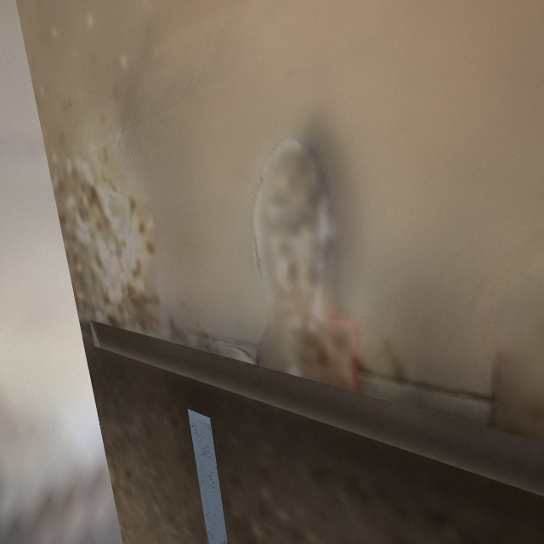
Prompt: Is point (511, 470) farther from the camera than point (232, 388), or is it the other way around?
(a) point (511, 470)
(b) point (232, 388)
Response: (b) point (232, 388)

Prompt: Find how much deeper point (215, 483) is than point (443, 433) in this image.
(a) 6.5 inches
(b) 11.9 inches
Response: (a) 6.5 inches

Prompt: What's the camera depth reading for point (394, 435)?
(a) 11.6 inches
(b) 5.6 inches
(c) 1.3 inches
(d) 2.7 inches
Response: (a) 11.6 inches

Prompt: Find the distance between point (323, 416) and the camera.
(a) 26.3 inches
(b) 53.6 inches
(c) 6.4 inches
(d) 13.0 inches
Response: (d) 13.0 inches

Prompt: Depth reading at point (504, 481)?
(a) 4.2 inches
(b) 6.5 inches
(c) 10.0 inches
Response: (c) 10.0 inches

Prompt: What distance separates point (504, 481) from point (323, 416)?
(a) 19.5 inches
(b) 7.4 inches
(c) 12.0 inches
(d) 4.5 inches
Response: (d) 4.5 inches

